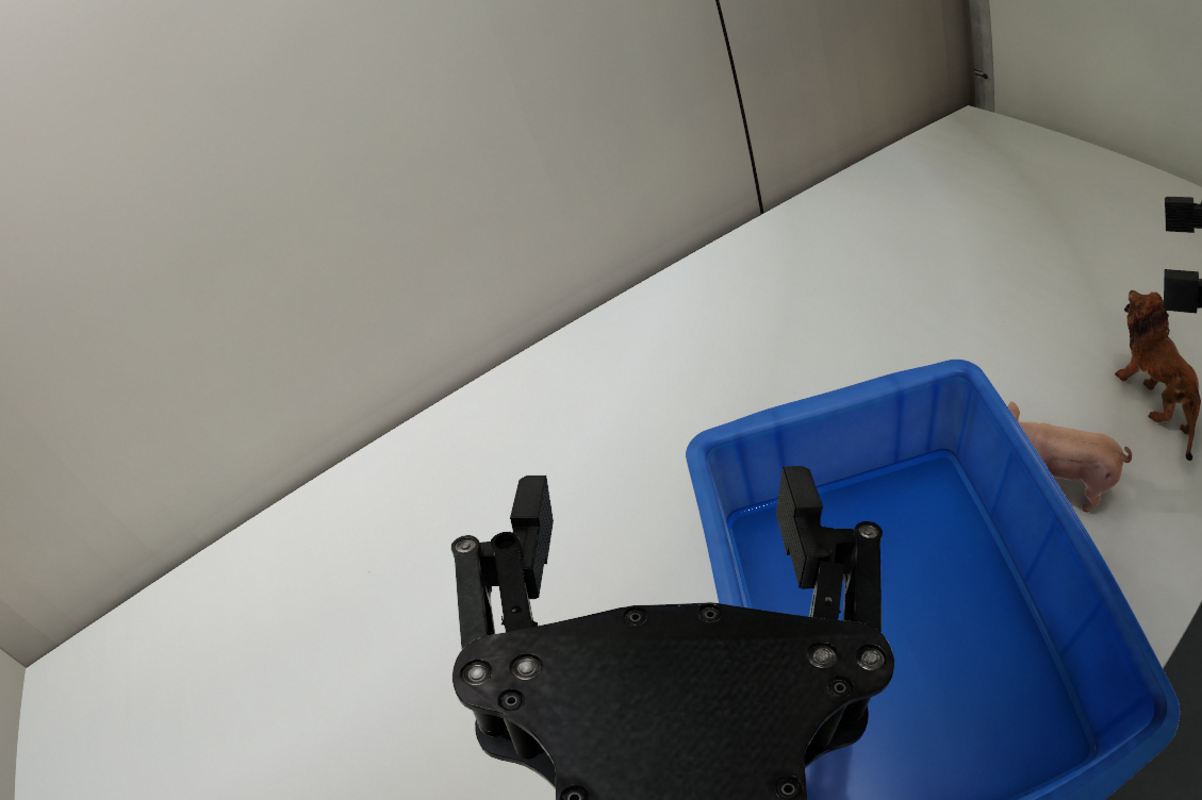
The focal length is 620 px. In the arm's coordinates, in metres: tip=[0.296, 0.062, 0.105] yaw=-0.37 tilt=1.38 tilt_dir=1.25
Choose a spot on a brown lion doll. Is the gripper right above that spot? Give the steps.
Brown lion doll: pixel (1145, 347)
Spot straight below the gripper: (737, 700)
Offset right in the picture ≈ 0.316 m
Offset up in the picture ≈ 0.146 m
Picture right, in the arm's axes = (cos(yaw), sin(yaw)) = (cos(-0.37), sin(-0.37)) = (0.932, -0.362)
Picture up, in the arm's axes = (-sin(yaw), cos(yaw)) = (0.362, 0.932)
Move = offset right × picture right + offset up × picture up = 0.316 × (0.932, -0.362) + 0.146 × (0.362, 0.932) = (0.347, 0.022) m
Goal = tip + move = (0.296, 0.062) + (0.347, 0.022) = (0.643, 0.084) m
Length of the move = √(0.347² + 0.022²) = 0.348 m
Lined up (within 0.02 m)? 0.348 ≥ 0.02, so no
